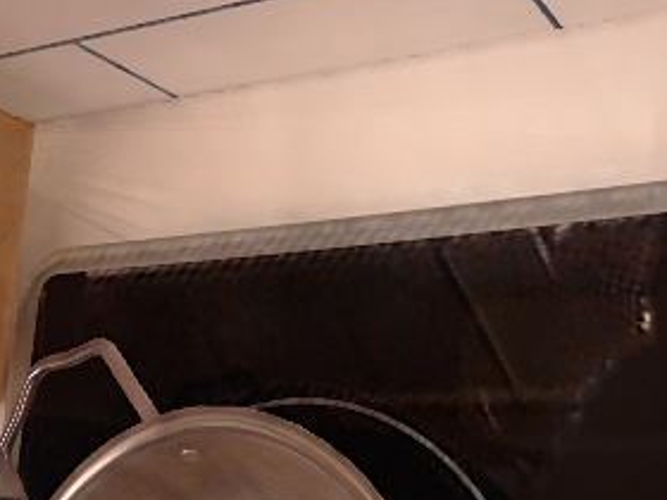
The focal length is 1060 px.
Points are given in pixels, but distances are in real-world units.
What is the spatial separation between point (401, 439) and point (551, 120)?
7.1 centimetres

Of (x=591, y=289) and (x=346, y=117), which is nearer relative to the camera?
(x=591, y=289)

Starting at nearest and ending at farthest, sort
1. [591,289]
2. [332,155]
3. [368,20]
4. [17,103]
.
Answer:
[591,289], [368,20], [332,155], [17,103]

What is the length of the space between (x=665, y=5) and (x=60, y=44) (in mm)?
129

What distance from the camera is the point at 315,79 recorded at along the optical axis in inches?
9.66

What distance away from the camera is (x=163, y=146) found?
26.4 cm

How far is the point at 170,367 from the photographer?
0.242 metres

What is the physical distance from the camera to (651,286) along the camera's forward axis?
0.622 feet

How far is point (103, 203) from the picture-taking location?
270 mm

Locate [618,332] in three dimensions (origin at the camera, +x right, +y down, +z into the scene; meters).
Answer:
(0.052, 0.015, 0.191)

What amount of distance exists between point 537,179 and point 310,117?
0.059 m

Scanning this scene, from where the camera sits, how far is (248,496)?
0.216m

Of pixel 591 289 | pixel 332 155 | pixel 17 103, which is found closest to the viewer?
pixel 591 289

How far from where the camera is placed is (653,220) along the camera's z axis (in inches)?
7.57

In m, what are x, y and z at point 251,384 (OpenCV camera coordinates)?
(-0.017, 0.029, 0.230)

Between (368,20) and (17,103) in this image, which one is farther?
(17,103)

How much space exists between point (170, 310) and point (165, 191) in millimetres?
32

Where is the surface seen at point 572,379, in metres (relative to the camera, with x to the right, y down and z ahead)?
(0.044, 0.024, 0.194)

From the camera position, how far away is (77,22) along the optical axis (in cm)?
22.7

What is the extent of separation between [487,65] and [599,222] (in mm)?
46

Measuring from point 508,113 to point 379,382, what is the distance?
0.201 ft

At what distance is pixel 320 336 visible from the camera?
224 millimetres
